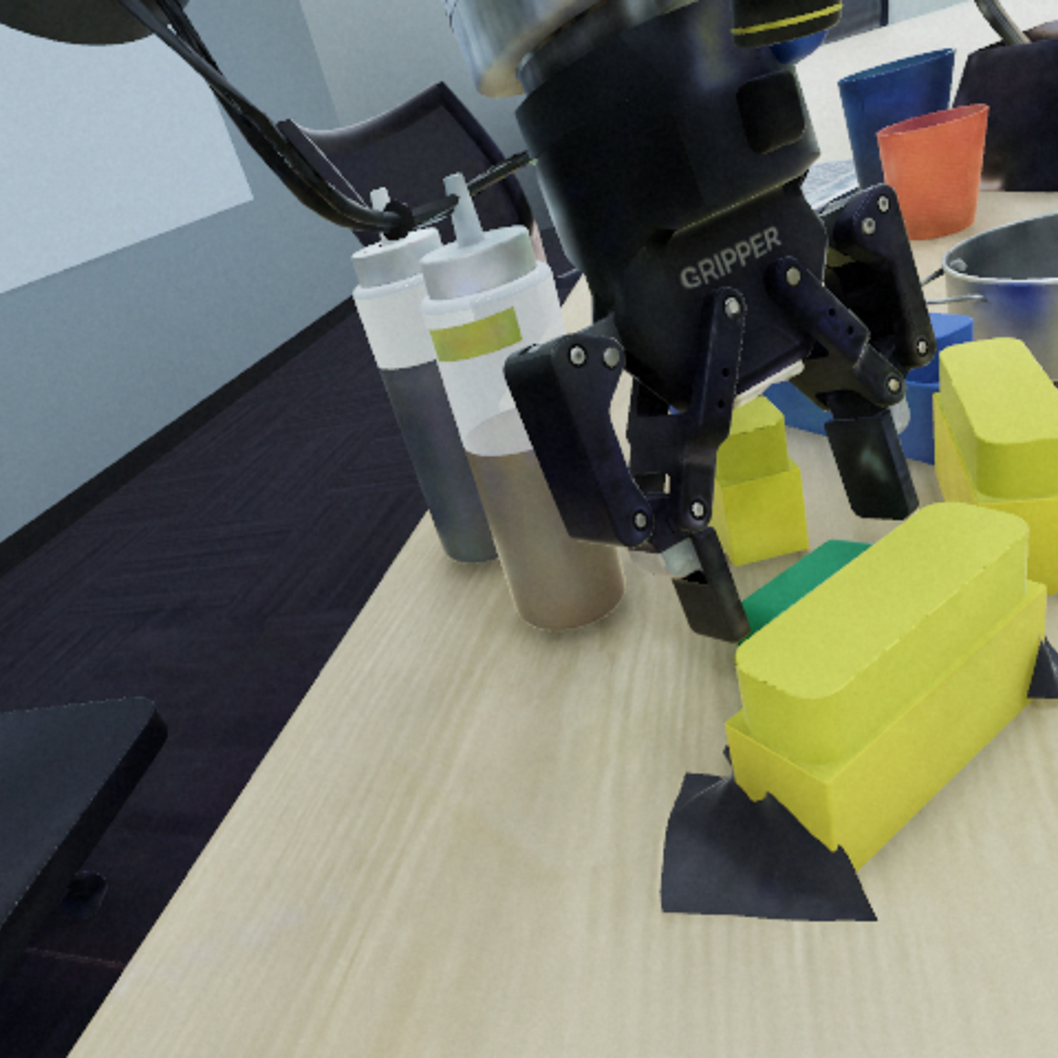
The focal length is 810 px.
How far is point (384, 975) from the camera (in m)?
0.219
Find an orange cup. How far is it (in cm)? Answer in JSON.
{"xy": [933, 146], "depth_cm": 60.3}
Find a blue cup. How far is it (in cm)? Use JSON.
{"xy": [915, 76], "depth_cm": 63.9}
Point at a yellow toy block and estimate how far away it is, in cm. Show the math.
Location: (889, 624)
Edges: (754, 801), (1027, 537)
Apparent span = √((1027 − 754)² + (801 − 537)²) = 380 px
Physical span ≈ 9.9 cm
Distance = focal length × physical span ÷ apparent span = 810 × 9.9 ÷ 380 = 21.1 cm
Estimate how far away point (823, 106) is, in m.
1.578
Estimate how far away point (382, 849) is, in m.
0.258
